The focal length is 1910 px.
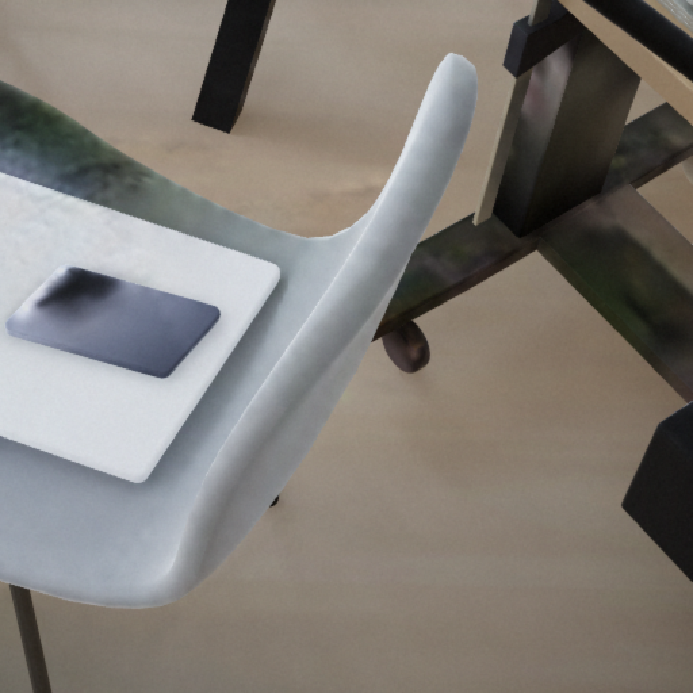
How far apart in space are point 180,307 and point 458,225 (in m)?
0.66

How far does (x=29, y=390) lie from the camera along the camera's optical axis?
4.926 feet

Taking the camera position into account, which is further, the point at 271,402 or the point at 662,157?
the point at 662,157

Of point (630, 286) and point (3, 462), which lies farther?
point (630, 286)

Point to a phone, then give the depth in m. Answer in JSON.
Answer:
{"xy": [152, 325], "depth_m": 1.541}

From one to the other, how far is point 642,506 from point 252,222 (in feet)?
1.78

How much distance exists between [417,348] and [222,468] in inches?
36.15

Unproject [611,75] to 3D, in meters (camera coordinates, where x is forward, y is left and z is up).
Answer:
(1.996, -0.277, 0.284)

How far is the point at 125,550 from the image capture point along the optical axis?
1437 mm

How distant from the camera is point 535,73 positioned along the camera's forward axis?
6.491ft

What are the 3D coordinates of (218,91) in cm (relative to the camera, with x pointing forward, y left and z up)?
(230.9, 15.5, 30.8)

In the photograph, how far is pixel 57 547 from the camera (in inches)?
56.85

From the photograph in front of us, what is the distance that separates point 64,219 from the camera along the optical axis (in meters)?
1.60

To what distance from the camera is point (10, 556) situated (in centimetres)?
143.6

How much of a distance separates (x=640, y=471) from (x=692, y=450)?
0.09 m

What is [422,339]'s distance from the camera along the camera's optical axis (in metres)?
2.09

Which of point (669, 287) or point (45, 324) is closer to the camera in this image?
point (45, 324)

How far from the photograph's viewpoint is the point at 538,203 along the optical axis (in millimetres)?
2113
